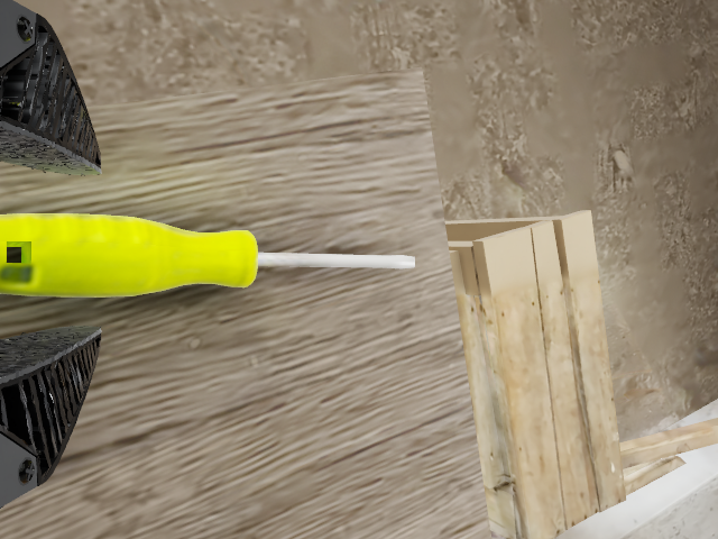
1. From the camera's point of view, which is nearer: point (680, 128) or the neon yellow screwdriver located at (102, 254)?
Depth-wise, of point (680, 128) and the neon yellow screwdriver located at (102, 254), the nearer is the neon yellow screwdriver located at (102, 254).
2. Does the camera see point (99, 180) from a shorter distance than point (518, 341)? Answer yes or no.
Yes
3. How far does point (220, 297) lie from the point of view of this shot?
In this image, the depth of point (220, 297) is roughly 25.9 cm.
4. The neon yellow screwdriver located at (102, 254) and point (99, 180): distance?
The neon yellow screwdriver located at (102, 254) and point (99, 180) sit about 3.8 cm from each other.
